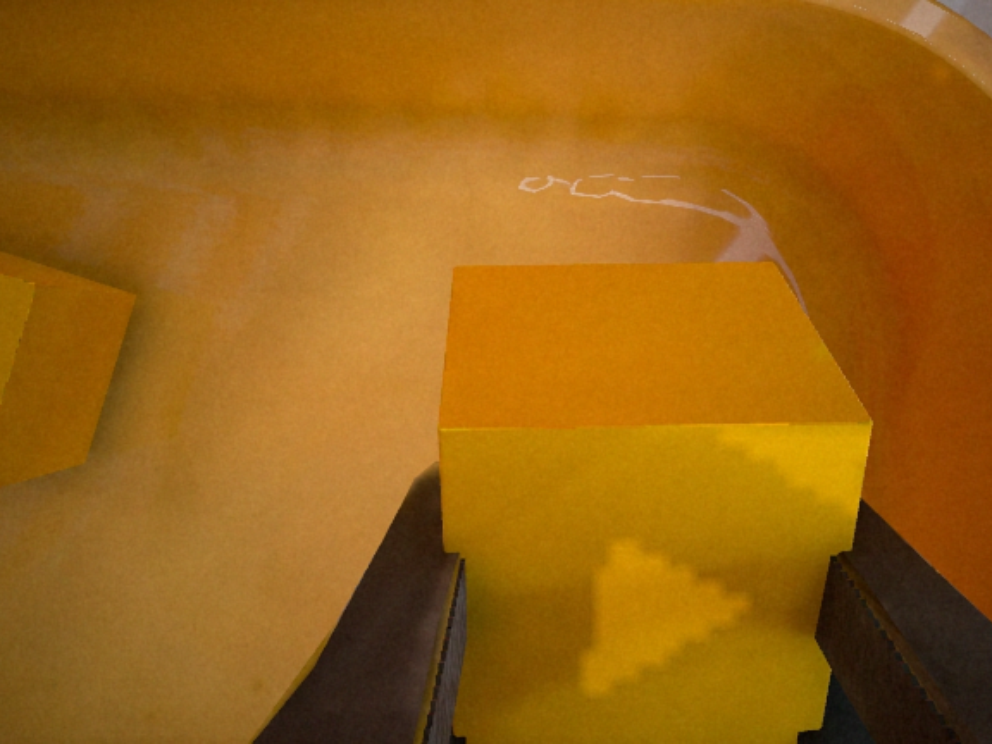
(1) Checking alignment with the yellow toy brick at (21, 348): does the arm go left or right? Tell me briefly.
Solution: Confirmed: left.
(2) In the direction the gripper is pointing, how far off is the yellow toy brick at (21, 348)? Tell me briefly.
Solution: Approx. 5.0 centimeters.
